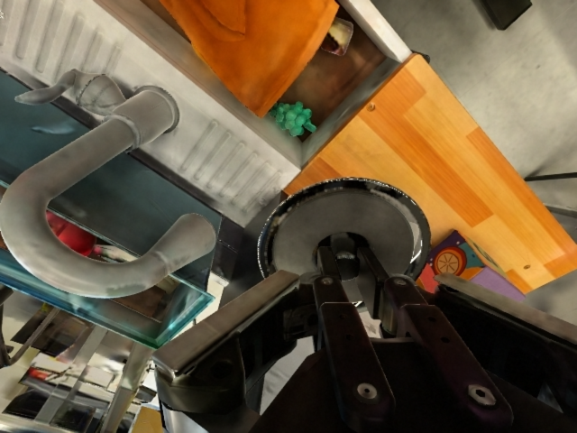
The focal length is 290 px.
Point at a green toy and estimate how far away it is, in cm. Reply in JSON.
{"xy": [291, 122], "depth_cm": 37.5}
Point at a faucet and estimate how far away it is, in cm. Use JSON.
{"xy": [152, 117], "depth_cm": 27.0}
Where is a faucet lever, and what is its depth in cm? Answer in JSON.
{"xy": [46, 94], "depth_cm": 21.7}
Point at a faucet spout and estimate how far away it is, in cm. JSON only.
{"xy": [17, 217], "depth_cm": 14.7}
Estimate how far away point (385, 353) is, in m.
0.09
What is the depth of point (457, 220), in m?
0.38
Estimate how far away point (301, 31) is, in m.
0.28
